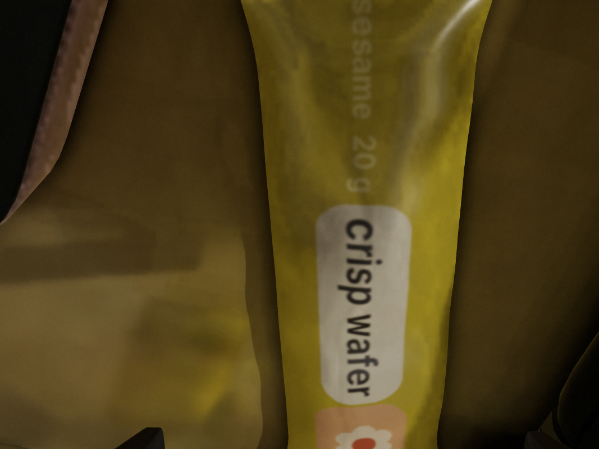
The point at (19, 326) appears at a camera distance of 17 centimetres.
Relative to the camera, the point at (95, 399) sits at a depth of 19 centimetres.
The point at (170, 289) lies at roughly 16 centimetres from the camera.
The direct distance between the point at (100, 408) and the point at (512, 288) works out to 13 centimetres.
With the point at (512, 288) set to zero depth, the point at (100, 408) sits at 3 centimetres.
From the camera's viewpoint, the closer of the point at (554, 239) and the point at (109, 44) is the point at (109, 44).
